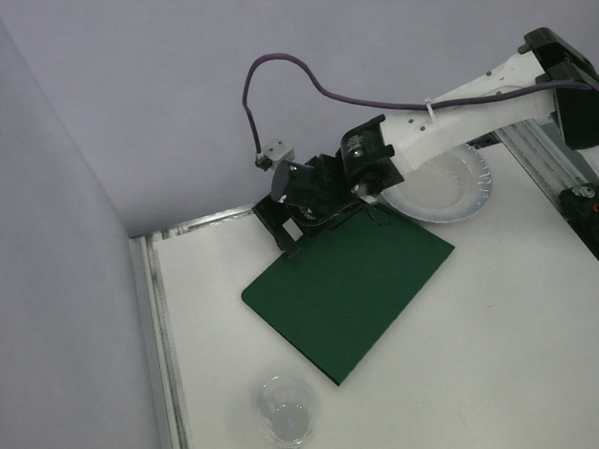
**Which lies at the greater depth: the surface at column 145, row 255 or the clear cup at column 289, row 395?**
The surface at column 145, row 255 is farther.

**In this photo, does the surface at column 341, row 401 lie less than 50 inches from the point the shot was taken from? Reply YES or NO.**
YES

**Does the surface at column 179, row 147 lie beyond 50 inches of the camera? Reply YES or NO.**
NO

**How far does the surface at column 145, row 255 sit from the surface at column 226, row 140?**
The distance is about 10 inches.

